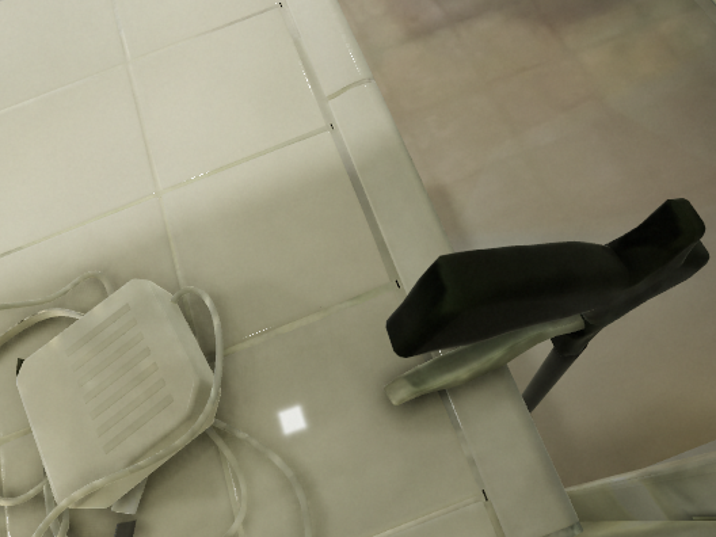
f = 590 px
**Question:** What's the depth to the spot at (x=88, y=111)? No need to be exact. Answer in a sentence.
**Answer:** That's 38 cm.

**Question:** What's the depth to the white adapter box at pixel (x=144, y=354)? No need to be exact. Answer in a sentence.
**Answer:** That's 27 cm.

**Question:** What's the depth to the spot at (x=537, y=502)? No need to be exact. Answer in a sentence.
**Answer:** That's 25 cm.

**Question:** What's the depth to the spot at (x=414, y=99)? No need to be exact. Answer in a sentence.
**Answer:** That's 148 cm.

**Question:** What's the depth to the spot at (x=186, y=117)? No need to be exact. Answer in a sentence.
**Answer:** That's 37 cm.

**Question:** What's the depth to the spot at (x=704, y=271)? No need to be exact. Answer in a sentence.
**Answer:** That's 121 cm.

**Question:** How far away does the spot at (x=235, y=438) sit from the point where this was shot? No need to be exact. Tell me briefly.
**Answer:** Approximately 28 cm.

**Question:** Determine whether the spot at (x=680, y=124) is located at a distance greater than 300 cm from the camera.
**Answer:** No.

